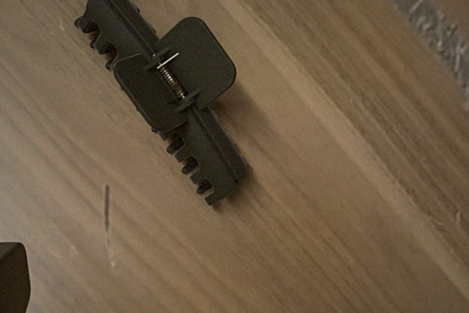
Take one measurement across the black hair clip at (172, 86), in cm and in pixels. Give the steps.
Actual span ≈ 4.4 cm
Edge pixels: (139, 111), (224, 49)
Span in the image = √((224 - 139)² + (111 - 49)²) = 105 px
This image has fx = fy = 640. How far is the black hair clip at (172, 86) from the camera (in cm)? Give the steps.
Depth = focal length × actual span / span in the image = 640 × 4.4 / 105 = 26.8 cm
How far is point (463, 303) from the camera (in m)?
0.342
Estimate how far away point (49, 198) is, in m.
0.295
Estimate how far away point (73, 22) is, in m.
0.304
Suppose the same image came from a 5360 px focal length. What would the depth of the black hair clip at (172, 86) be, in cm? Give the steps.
Depth = focal length × actual span / span in the image = 5360 × 4.4 / 105 = 224.6 cm
